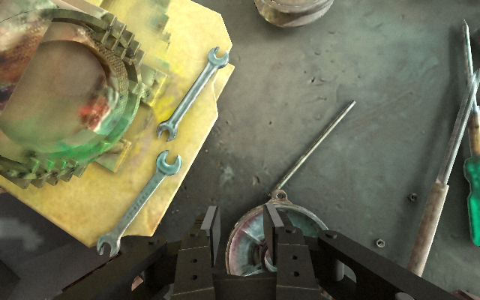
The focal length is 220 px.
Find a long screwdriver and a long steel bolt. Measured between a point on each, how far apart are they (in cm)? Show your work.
Long screwdriver: pixel (431, 212), depth ≈ 20.8 cm
Long steel bolt: pixel (334, 121), depth ≈ 23.6 cm
Offset across the image ≈ 11.9 cm
Depth offset = 23.6 − 20.8 = 2.8 cm
Straight-line distance = √(offset across the image² + depth offset²) = √(11.9² + 2.8²) = 12.2 cm
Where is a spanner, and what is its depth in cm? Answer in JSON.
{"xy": [172, 169], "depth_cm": 20.4}
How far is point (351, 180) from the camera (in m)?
0.24
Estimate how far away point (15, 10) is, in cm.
9.8
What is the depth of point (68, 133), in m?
0.17
